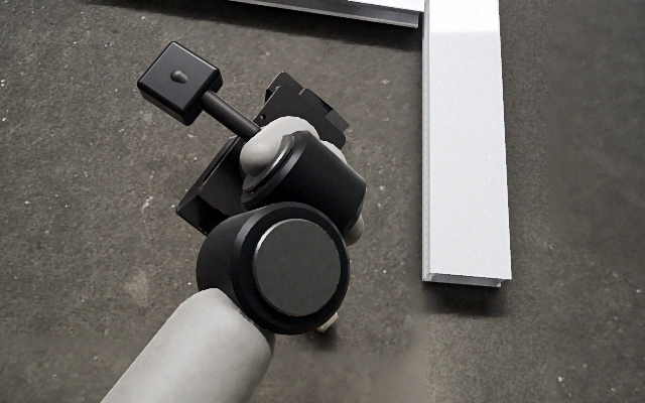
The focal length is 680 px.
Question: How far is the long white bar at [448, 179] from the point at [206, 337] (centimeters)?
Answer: 47.5 centimeters

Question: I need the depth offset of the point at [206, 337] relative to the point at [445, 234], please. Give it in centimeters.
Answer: -40.5 centimeters

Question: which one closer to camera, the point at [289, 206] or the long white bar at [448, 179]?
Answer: the point at [289, 206]

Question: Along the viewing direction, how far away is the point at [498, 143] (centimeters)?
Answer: 75.4 centimeters

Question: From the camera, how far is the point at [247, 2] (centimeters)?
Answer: 82.3 centimeters

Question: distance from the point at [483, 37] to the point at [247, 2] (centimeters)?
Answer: 28.6 centimeters

